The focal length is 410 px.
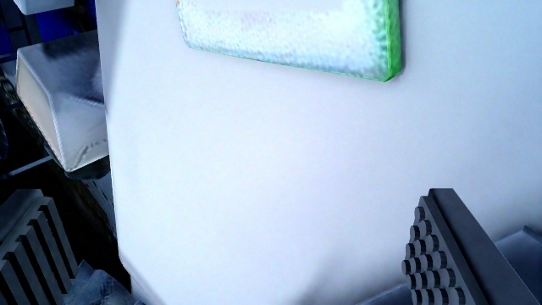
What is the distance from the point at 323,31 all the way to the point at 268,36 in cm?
5.2

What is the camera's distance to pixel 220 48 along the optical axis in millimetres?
361

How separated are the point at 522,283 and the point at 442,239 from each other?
1.4 cm

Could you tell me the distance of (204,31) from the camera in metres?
0.366

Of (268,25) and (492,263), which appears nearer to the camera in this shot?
(492,263)

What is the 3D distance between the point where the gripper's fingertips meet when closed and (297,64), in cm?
22.7

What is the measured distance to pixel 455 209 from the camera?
78 millimetres

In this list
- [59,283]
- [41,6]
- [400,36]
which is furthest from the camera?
[41,6]

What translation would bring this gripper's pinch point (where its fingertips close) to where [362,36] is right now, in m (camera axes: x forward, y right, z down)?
(0.164, 0.066, -0.087)

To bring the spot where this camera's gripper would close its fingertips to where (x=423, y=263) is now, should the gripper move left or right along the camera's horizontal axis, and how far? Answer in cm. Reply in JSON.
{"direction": "right", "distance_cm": 3.7}

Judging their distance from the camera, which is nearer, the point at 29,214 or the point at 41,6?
the point at 29,214

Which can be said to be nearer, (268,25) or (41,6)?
(268,25)

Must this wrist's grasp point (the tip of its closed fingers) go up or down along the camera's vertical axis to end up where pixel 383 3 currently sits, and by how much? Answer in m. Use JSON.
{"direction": "up", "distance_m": 0.101}

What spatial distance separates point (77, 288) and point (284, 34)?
1145 mm

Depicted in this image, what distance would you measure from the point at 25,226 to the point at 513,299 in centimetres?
8.3

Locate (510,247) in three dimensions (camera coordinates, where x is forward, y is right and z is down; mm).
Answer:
(258, 150, 60)

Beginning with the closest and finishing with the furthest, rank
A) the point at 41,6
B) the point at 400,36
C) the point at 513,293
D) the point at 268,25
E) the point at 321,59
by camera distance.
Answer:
1. the point at 513,293
2. the point at 400,36
3. the point at 321,59
4. the point at 268,25
5. the point at 41,6

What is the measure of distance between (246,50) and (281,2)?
2.32 inches

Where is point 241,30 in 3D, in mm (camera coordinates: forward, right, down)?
(334, -24, -99)

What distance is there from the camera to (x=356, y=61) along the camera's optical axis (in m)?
0.272

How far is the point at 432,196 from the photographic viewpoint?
0.271 feet

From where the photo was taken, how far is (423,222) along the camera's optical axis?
3.14 inches

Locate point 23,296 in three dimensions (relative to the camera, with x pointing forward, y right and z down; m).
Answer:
(0.073, -0.044, 0.026)

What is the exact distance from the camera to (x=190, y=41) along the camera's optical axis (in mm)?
386

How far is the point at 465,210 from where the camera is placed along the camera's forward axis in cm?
7.8

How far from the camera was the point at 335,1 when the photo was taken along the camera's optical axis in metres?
0.263
